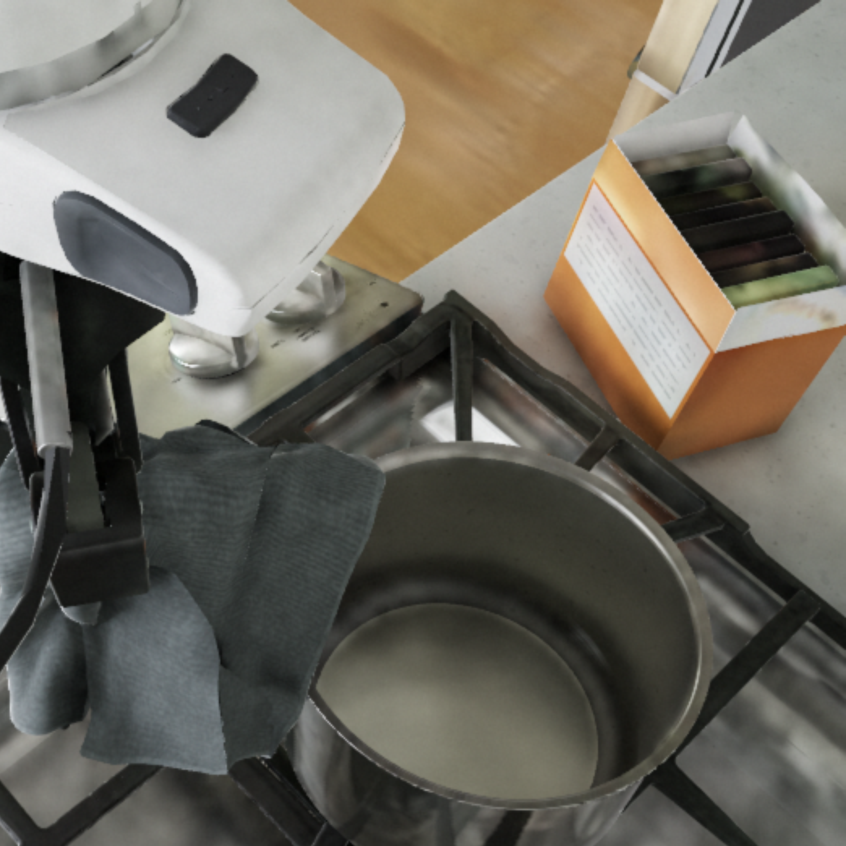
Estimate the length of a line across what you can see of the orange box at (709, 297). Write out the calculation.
Actual span ≈ 17.3 cm
Edges: (593, 173), (802, 396)
Apparent span = sqrt((802 - 593)^2 + (396 - 173)^2) = 306 px
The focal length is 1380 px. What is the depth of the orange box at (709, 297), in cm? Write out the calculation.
Depth = focal length * actual span / apparent span = 1380 * 17.3 / 306 = 78.0 cm
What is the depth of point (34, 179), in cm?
26.2
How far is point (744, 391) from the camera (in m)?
0.76
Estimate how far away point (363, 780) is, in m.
0.53
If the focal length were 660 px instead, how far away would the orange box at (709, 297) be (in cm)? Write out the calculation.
Depth = focal length * actual span / apparent span = 660 * 17.3 / 306 = 37.3 cm
